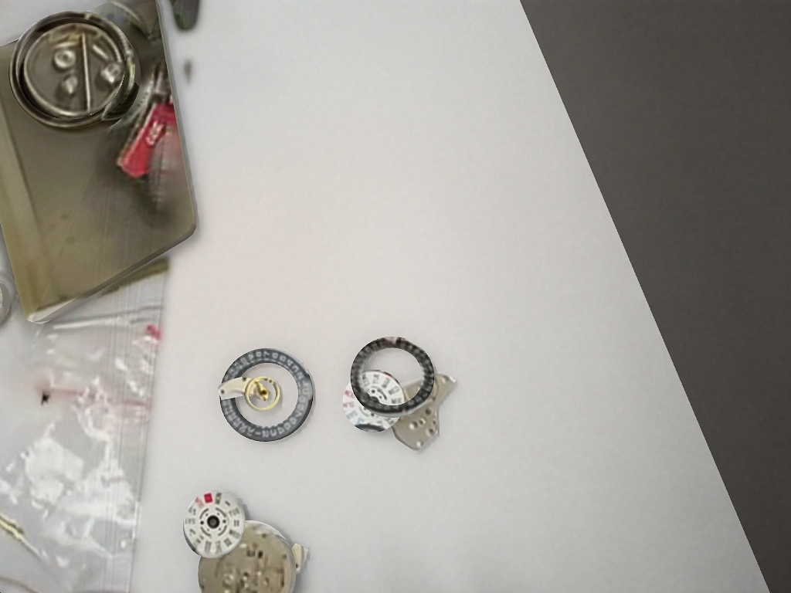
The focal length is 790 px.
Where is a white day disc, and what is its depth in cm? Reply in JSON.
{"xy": [216, 510], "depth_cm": 21.5}
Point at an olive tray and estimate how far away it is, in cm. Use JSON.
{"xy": [88, 120], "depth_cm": 22.0}
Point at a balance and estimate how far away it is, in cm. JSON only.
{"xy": [242, 390], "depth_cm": 21.8}
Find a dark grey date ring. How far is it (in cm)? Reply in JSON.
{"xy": [302, 411], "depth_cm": 22.0}
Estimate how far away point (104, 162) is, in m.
0.23
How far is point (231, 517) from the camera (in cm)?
21.3
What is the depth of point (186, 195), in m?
0.22
